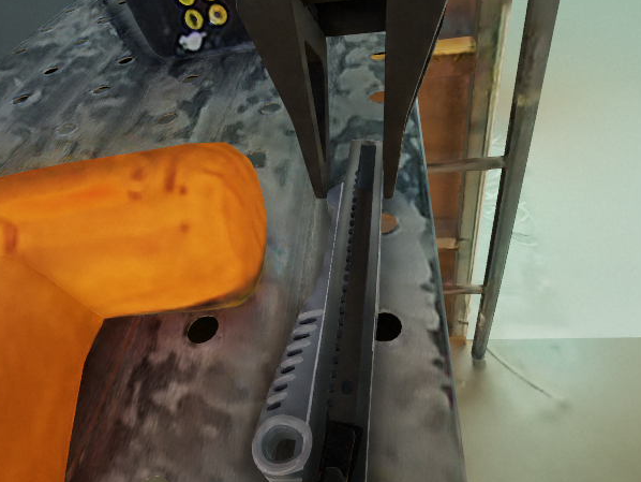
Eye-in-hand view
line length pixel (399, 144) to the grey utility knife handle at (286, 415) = 10 cm
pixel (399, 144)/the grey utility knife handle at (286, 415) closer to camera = The grey utility knife handle at (286, 415)
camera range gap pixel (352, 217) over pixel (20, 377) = 6 cm
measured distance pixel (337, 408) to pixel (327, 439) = 1 cm
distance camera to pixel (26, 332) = 13 cm
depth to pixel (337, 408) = 12 cm
